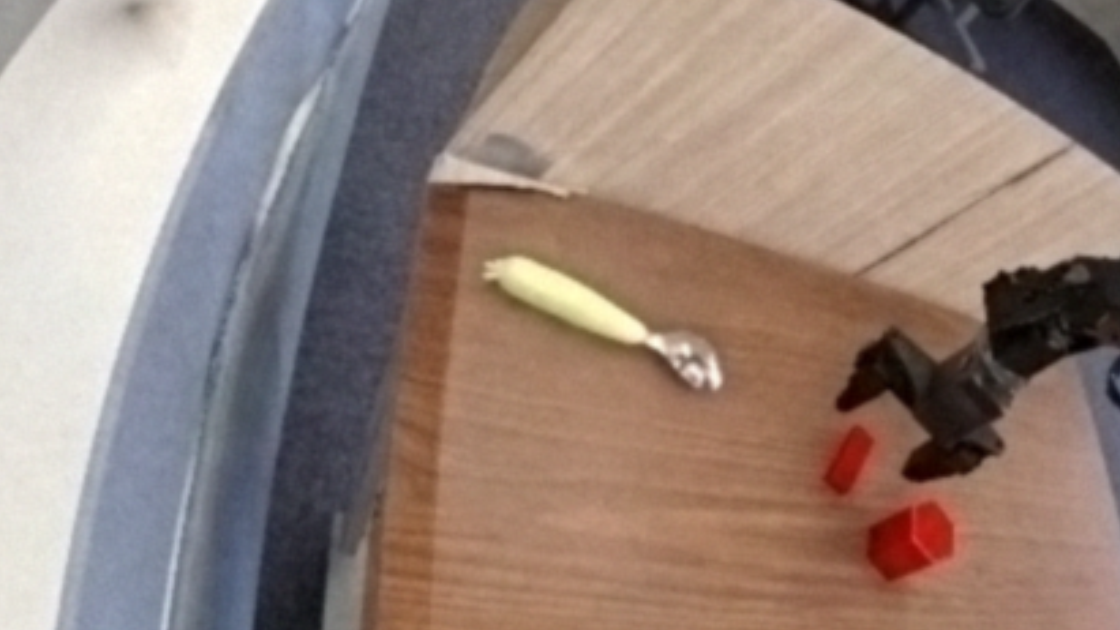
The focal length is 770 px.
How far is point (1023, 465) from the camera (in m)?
0.55
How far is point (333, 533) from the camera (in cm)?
96.4
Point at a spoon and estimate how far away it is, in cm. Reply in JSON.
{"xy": [573, 298], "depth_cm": 41.6}
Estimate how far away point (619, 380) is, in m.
0.42
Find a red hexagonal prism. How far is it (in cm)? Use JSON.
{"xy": [892, 557], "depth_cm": 42.6}
